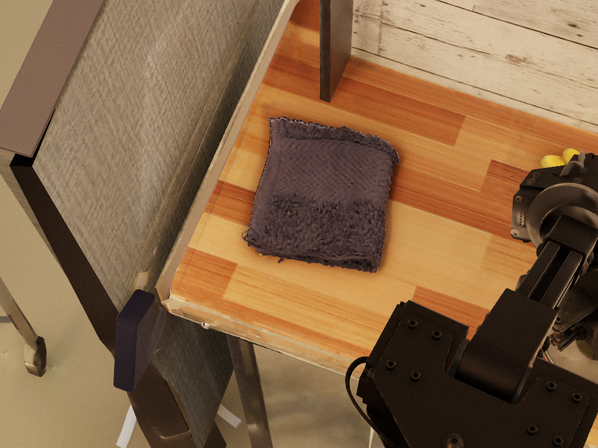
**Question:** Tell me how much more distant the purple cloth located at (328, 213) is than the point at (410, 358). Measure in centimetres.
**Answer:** 43.3

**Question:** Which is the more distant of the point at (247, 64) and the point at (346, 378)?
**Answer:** point at (247, 64)

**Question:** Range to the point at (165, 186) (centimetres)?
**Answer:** 106.4

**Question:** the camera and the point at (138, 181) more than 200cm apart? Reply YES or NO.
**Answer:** NO

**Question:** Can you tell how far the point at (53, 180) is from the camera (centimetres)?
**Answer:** 85.1

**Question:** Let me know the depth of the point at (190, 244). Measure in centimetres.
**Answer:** 105.6

